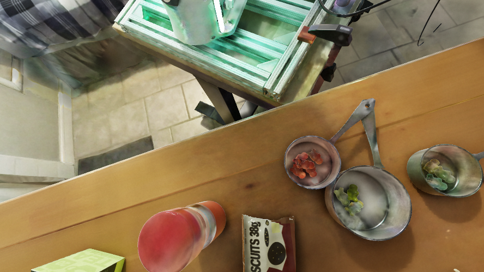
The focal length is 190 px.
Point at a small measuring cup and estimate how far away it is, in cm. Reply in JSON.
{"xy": [470, 184], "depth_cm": 22.4}
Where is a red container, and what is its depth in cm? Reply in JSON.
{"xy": [213, 213], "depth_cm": 23.3}
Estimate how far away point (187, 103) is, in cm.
136.0
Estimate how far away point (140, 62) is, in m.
1.52
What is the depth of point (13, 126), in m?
1.12
